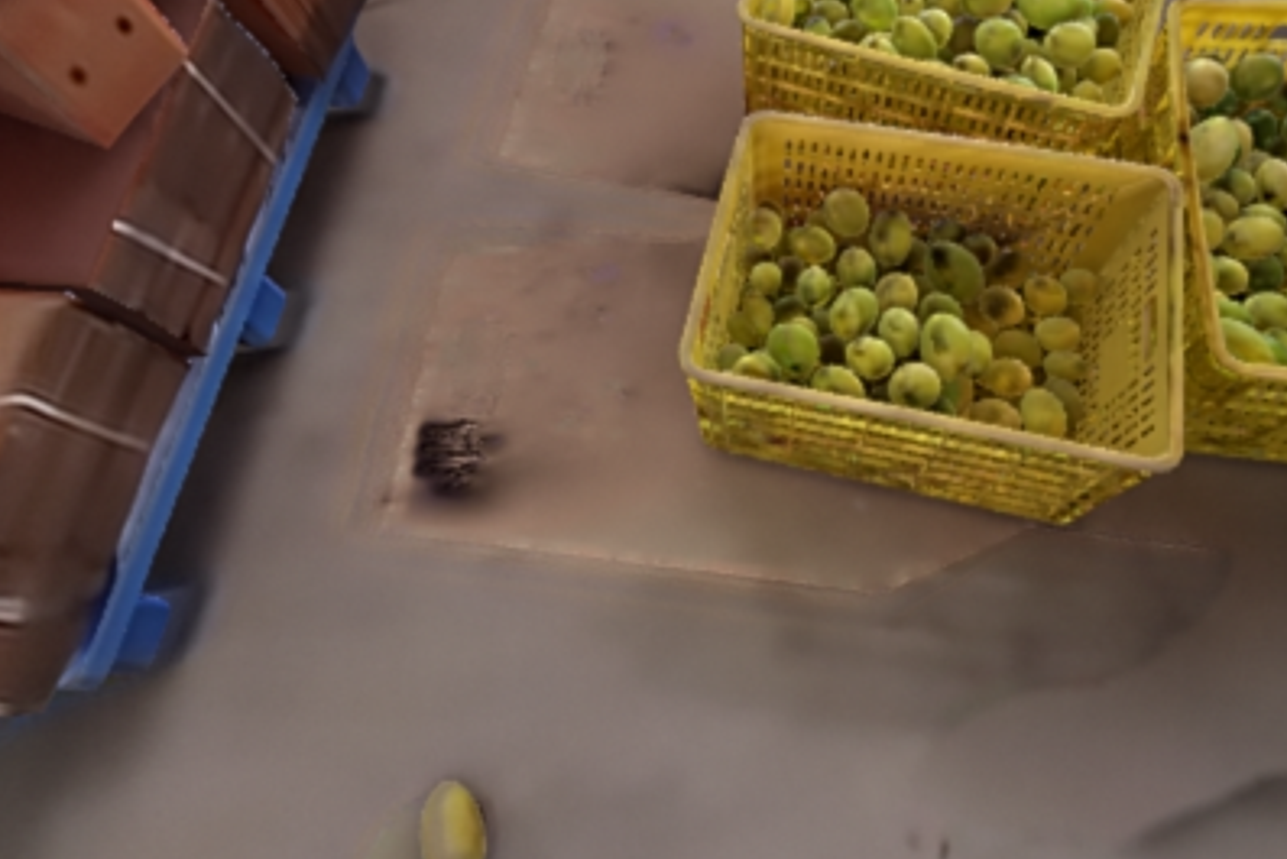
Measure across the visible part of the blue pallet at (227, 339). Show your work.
Actual size ≈ 84.8 cm
Edge pixels: (100, 683), (322, 84)
Apparent size = √((322 − 100)² + (683 − 84)²) = 639 px
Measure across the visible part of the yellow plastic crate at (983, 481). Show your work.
Actual size ≈ 48.7 cm
Edge pixels: (697, 283), (1183, 356)
Apparent size = √((1183 − 697)² + (356 − 283)²) = 491 px
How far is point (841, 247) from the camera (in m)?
1.056
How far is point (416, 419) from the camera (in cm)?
113.4
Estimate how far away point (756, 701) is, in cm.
95.0
